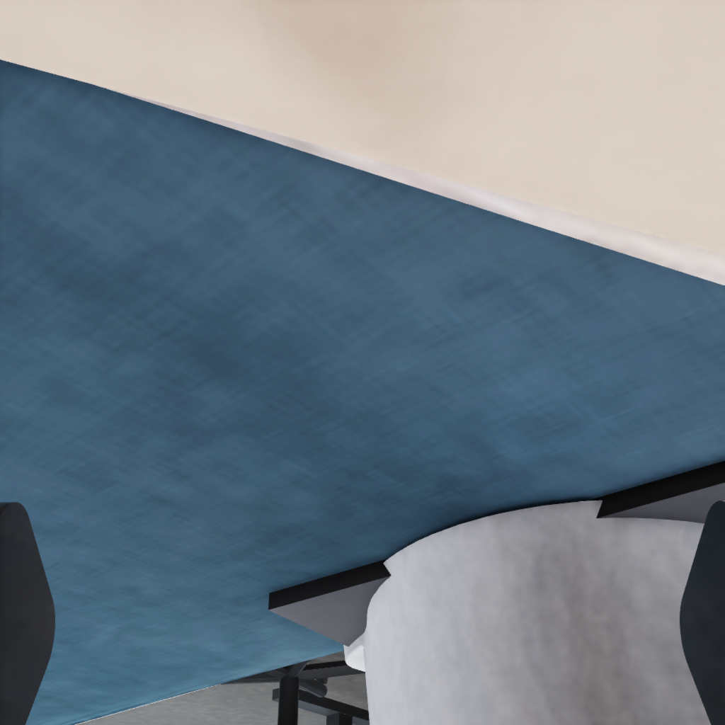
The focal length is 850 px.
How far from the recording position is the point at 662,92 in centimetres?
12.5

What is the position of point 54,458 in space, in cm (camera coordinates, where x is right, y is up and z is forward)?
(-8.1, -2.5, 22.2)

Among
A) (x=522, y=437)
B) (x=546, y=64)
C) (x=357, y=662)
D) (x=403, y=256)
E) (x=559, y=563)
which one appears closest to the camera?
(x=546, y=64)

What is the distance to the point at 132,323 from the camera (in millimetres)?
178

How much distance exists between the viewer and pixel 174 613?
31.2 cm

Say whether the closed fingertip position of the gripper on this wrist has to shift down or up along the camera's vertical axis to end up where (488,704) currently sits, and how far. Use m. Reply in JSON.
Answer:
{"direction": "down", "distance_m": 0.072}

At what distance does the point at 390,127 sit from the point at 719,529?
76 millimetres

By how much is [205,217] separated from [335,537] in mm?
136

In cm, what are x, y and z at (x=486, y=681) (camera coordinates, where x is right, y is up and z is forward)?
(3.4, -8.8, 23.3)

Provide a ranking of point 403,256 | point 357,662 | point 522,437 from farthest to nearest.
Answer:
point 357,662, point 522,437, point 403,256

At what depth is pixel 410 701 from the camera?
10.06 inches

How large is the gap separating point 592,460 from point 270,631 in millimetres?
162

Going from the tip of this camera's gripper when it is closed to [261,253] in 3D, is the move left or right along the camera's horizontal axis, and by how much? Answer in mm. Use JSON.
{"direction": "left", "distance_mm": 20}

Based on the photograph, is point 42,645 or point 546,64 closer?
point 42,645

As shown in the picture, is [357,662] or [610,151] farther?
[357,662]

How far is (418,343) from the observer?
184mm

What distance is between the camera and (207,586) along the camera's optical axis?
0.958 ft

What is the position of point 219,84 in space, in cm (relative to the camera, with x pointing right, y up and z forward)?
(-2.1, 4.0, 12.3)

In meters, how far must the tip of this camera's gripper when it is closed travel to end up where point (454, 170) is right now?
0.07

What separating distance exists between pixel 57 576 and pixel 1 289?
0.15 m

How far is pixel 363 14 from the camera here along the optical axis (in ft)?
0.38

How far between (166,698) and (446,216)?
0.33 m

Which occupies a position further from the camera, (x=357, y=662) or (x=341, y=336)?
(x=357, y=662)

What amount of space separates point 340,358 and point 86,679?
0.26 m

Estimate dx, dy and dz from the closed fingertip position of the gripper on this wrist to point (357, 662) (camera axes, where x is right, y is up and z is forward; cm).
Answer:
(-0.2, -9.5, 23.8)

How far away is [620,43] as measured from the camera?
4.66 inches

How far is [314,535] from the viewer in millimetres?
260
